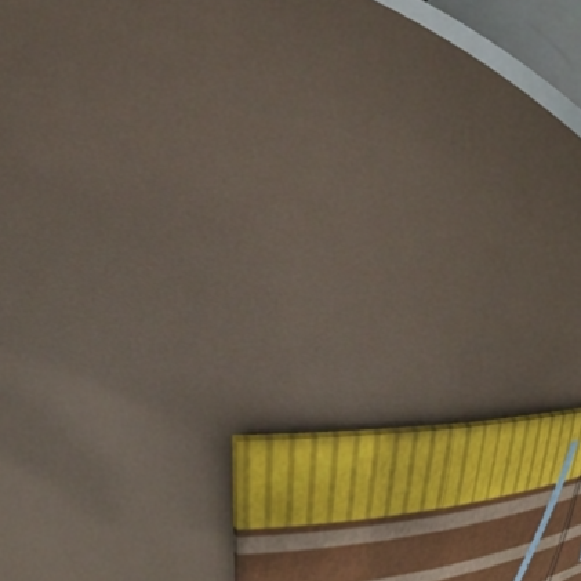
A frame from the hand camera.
I need the actual distance from point [526, 2] to point [195, 544], not the on-screen one.
Answer:
102.7 cm
I need the actual distance from point [425, 409] to point [73, 468], not the on-screen one.
Answer:
11.8 cm
I need the actual distance from point [10, 461] to point [39, 480], not the on-screen one.
Answer:
1.2 cm
